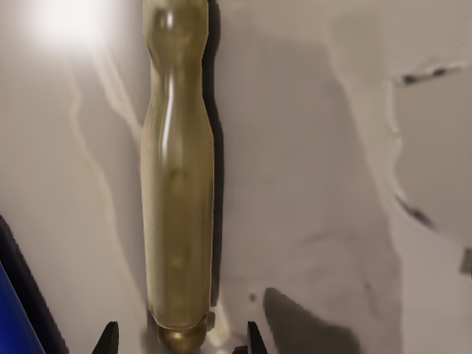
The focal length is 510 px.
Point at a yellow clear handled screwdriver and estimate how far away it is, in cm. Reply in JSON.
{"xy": [186, 289], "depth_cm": 11.4}
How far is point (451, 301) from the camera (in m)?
0.13
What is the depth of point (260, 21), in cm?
11.5
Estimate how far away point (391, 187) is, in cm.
12.4
